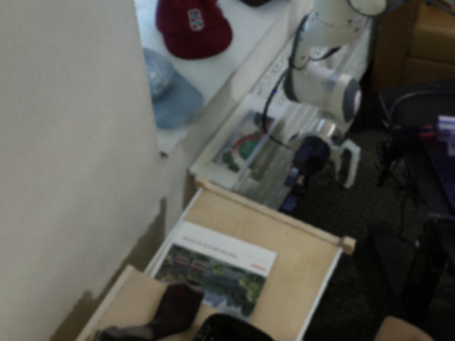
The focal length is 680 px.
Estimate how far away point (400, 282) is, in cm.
204.8
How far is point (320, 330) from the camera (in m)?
2.044
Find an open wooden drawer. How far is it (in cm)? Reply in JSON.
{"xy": [248, 217], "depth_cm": 150.7}
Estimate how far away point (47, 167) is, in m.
1.176
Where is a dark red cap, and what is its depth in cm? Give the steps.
Pixel: (195, 19)
Edge pixels: (159, 31), (219, 3)
Size in pixels = √((219 − 159)² + (31 − 3)²) = 66 px
Physical size ≈ 18.3 cm
Depth = focal length × physical size ÷ size in pixels = 680 × 18.3 ÷ 66 = 188.5 cm
